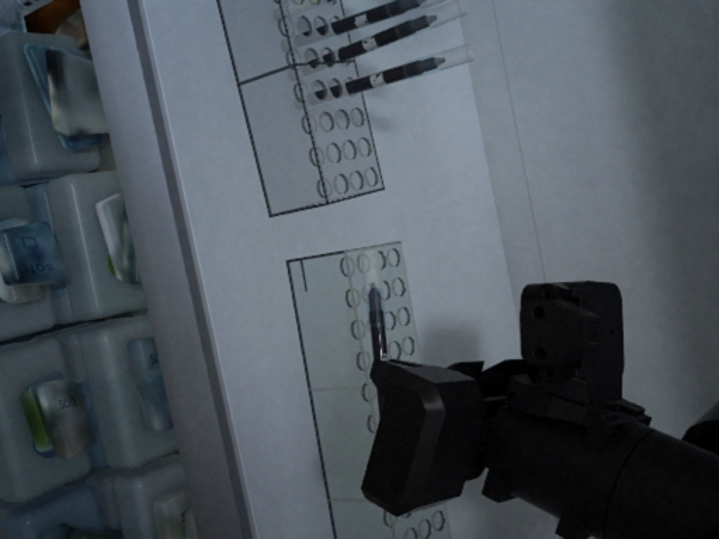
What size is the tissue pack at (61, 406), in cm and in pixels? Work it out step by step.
Actual size ≈ 8.2 cm
Endpoints: (54, 380), (76, 456)
Apparent size = sqrt((76 - 54)^2 + (456 - 380)^2) = 79 px
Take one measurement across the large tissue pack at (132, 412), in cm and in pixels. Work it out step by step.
Actual size ≈ 16.0 cm
Endpoints: (112, 323), (144, 463)
Apparent size = sqrt((144 - 112)^2 + (463 - 323)^2) = 144 px
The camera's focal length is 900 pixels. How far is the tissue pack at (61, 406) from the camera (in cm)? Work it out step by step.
Depth = focal length * actual size / apparent size = 900 * 8.2 / 79 = 93.4 cm
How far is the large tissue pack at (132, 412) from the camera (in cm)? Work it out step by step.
Depth = focal length * actual size / apparent size = 900 * 16.0 / 144 = 100.0 cm
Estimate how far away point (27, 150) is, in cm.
99.2
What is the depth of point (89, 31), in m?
0.50
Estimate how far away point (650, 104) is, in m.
0.68
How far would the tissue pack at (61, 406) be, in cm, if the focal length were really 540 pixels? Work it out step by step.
Depth = focal length * actual size / apparent size = 540 * 8.2 / 79 = 56.1 cm
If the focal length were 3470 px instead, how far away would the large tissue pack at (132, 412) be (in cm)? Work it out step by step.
Depth = focal length * actual size / apparent size = 3470 * 16.0 / 144 = 385.6 cm
